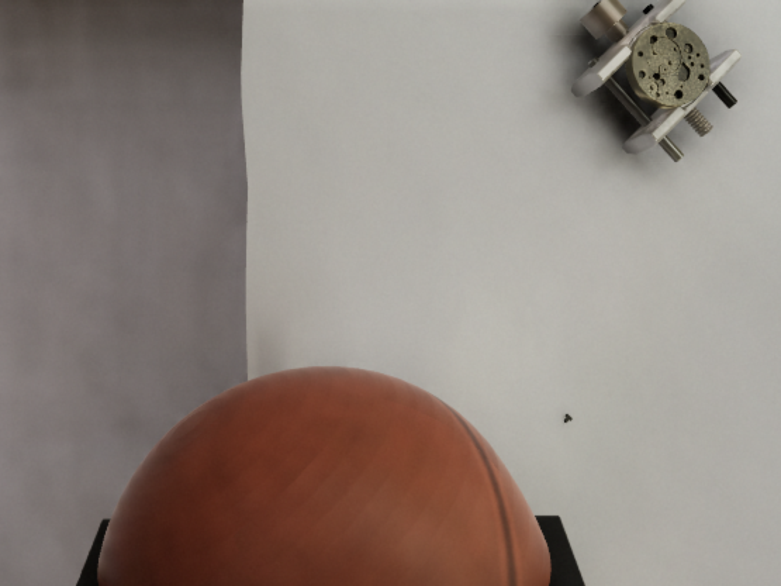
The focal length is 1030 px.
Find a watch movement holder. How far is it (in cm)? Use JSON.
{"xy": [671, 85], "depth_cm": 20.1}
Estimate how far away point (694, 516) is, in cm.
21.1
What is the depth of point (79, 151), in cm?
37.2
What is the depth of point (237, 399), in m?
0.13
